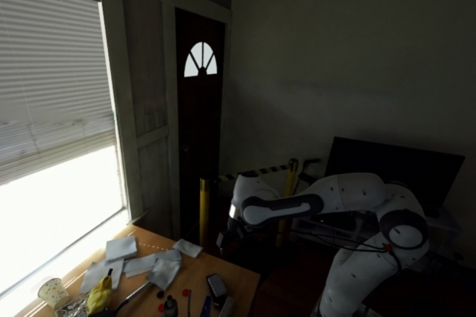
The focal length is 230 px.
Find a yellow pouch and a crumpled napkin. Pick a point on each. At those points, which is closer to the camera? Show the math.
Yellow pouch: at (104, 290), depth: about 102.9 cm
Crumpled napkin: at (169, 271), depth: about 119.0 cm
Depths: 102.9 < 119.0
Answer: yellow pouch
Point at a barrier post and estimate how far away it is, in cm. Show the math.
Position in the image: (277, 249)
Opposite edges: (266, 236), (288, 263)
Size in the image = sqrt((288 - 266)^2 + (263 - 236)^2) = 35 px
Physical size: about 34.5 cm
Distance from the camera = focal length * physical size / size in the image = 230 * 34.5 / 35 = 226.7 cm
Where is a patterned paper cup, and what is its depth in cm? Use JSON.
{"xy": [50, 289], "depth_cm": 100.5}
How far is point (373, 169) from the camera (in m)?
2.060
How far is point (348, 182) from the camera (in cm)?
65.6
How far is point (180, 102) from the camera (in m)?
1.879
